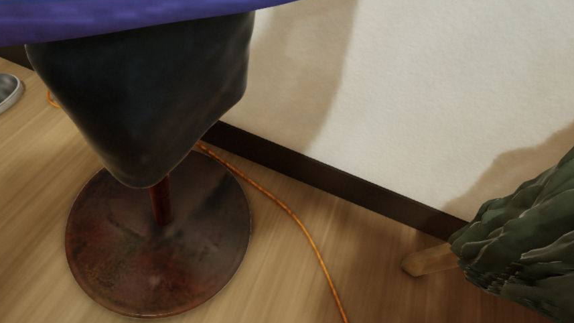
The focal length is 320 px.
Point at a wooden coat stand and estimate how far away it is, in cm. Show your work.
Location: (133, 268)
Endpoints: (65, 256), (251, 219)
Size in the image = √((251 − 65)² + (256 − 219)²) = 190 px
Actual size ≈ 37.7 cm
Distance = focal length × actual size ÷ size in the image = 320 × 37.7 ÷ 190 = 63.5 cm
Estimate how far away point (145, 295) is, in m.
0.612
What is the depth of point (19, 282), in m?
0.605
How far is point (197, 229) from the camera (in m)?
0.702
